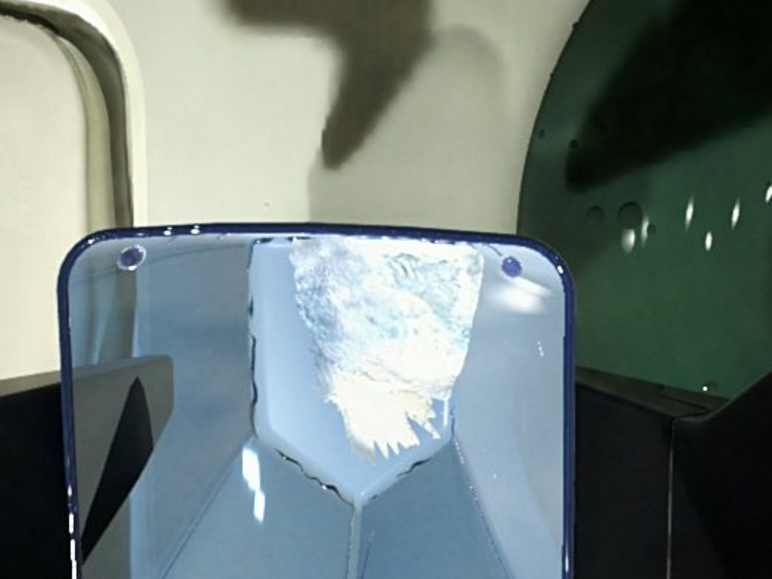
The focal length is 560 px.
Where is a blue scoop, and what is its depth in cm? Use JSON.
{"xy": [341, 463], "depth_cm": 14.2}
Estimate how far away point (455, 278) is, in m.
0.110
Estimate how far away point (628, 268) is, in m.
0.148
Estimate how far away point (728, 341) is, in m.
0.146
